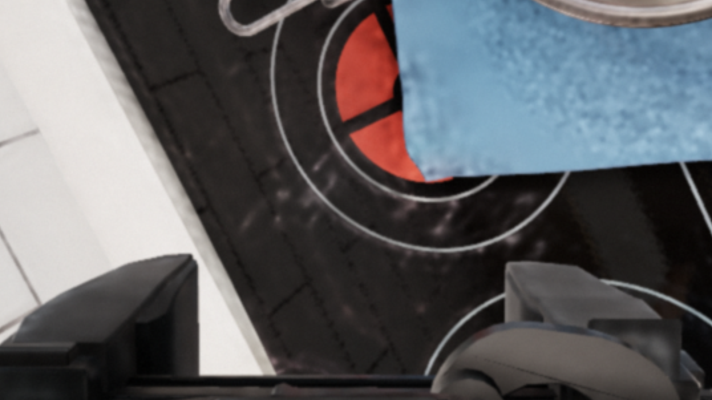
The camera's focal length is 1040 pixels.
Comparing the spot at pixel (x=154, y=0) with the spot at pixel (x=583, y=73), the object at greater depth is the spot at pixel (x=154, y=0).
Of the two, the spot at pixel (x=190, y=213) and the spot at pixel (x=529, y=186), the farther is the spot at pixel (x=190, y=213).
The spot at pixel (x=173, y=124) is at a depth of 31.7 cm.
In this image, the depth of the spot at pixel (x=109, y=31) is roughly 31.5 cm.
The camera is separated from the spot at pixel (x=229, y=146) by 31.1 cm.
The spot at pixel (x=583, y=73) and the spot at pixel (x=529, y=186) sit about 3.7 cm from each other.
